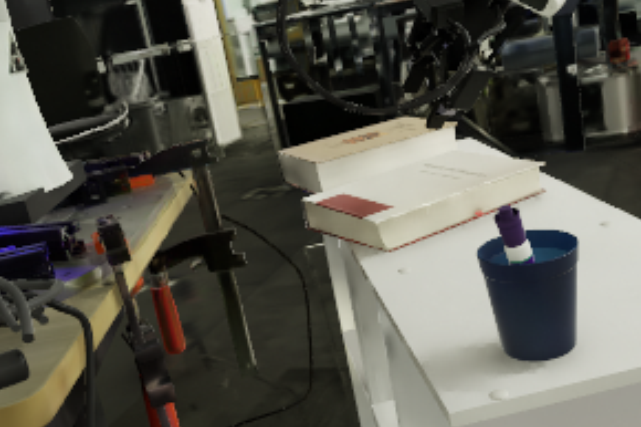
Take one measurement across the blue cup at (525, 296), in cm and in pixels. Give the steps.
Real size ≈ 6.3 cm
Opposite edges: (489, 296), (576, 296)
Size in pixels = 576 − 489 = 87 px
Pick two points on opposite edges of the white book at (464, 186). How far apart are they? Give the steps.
Real size ≈ 28.4 cm
Opposite edges: (323, 232), (543, 161)
Size in pixels = √((543 − 323)² + (232 − 161)²) = 231 px
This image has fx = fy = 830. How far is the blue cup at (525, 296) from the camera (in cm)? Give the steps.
Depth = focal length × real size / size in pixels = 830 × 6.3 / 87 = 60.1 cm
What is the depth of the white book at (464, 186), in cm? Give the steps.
Depth = focal length × real size / size in pixels = 830 × 28.4 / 231 = 102.0 cm
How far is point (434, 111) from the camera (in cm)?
95.7
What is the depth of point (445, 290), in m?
0.796
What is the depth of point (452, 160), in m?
1.117
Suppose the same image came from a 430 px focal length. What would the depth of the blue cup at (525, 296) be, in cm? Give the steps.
Depth = focal length × real size / size in pixels = 430 × 6.3 / 87 = 31.1 cm
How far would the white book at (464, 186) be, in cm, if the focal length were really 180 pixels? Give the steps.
Depth = focal length × real size / size in pixels = 180 × 28.4 / 231 = 22.1 cm
